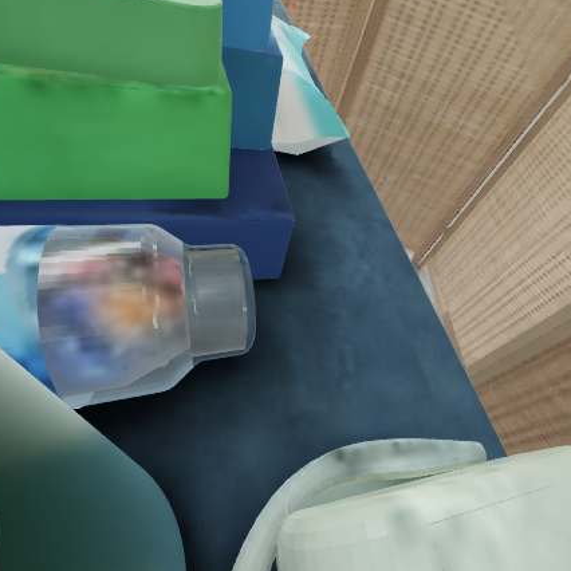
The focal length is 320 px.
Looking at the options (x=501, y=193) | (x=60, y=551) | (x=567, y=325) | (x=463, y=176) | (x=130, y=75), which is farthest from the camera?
(x=463, y=176)

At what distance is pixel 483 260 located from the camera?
878mm

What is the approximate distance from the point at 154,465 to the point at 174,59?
0.098 meters

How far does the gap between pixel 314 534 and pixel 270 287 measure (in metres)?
0.090

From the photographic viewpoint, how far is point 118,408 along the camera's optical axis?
0.092 m

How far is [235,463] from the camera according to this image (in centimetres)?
8.8

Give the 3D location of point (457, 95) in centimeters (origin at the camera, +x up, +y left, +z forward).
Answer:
(47.5, -43.8, 77.7)

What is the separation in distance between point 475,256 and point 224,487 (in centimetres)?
102.2

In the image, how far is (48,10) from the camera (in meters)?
0.063

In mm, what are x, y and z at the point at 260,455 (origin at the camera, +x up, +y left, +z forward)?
(-47, 6, 90)

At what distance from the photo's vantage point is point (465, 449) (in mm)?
64

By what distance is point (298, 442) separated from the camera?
9.4 cm

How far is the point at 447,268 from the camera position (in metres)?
1.042

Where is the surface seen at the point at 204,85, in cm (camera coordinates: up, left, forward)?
(4.8, 1.9, 7.8)

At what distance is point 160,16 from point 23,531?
0.084 metres

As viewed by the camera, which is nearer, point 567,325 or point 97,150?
point 97,150

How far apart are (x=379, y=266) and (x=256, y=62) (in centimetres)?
9.0

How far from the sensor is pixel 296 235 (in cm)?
14.5

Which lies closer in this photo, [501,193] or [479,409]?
[479,409]

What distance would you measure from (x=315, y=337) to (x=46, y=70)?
99 mm

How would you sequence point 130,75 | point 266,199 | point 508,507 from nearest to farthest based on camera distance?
point 508,507 < point 130,75 < point 266,199

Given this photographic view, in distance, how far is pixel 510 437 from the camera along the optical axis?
71.7 centimetres

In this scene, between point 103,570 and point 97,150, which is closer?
point 103,570
